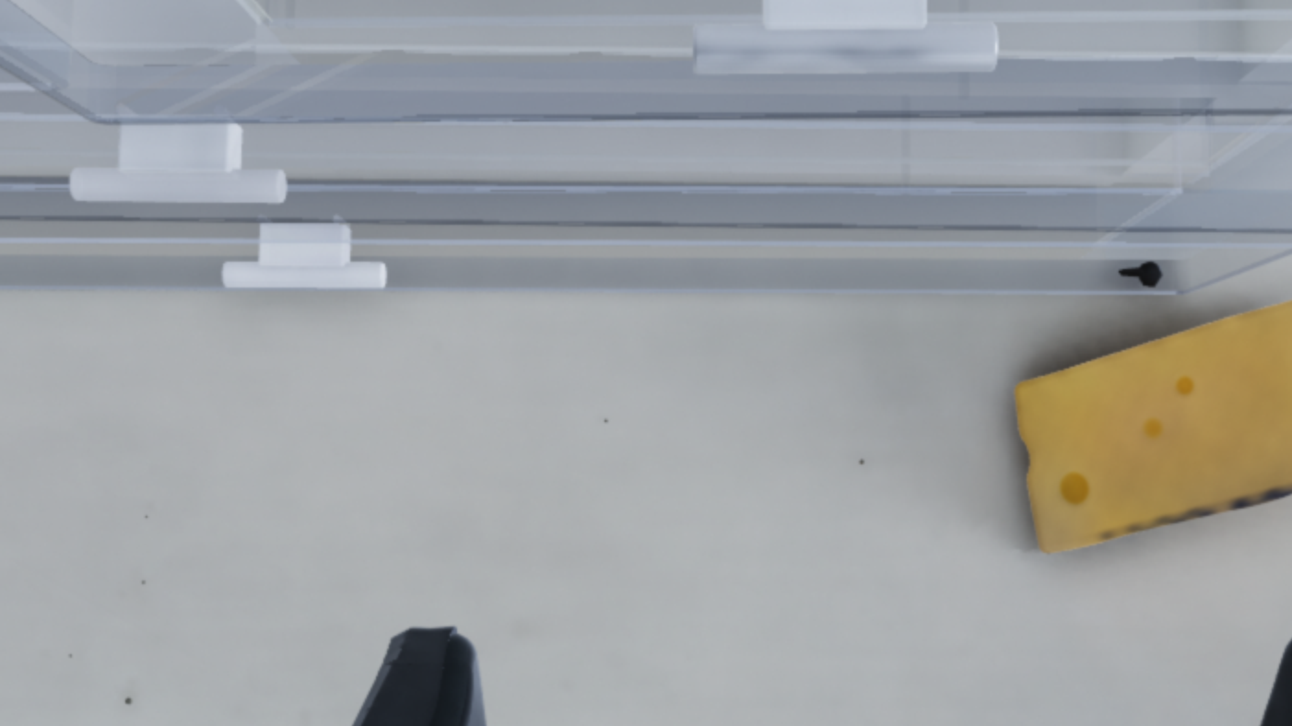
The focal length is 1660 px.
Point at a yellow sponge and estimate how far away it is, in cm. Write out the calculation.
Location: (1145, 406)
Opposite edges: (1173, 335), (1221, 512)
Apparent size = sqrt((1221 - 1173)^2 + (512 - 335)^2) = 183 px
Physical size ≈ 3.4 cm
Distance from the camera = focal length * physical size / apparent size = 1660 * 3.4 / 183 = 30.8 cm
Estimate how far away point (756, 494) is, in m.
0.335
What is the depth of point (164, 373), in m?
0.338
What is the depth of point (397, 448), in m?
0.337
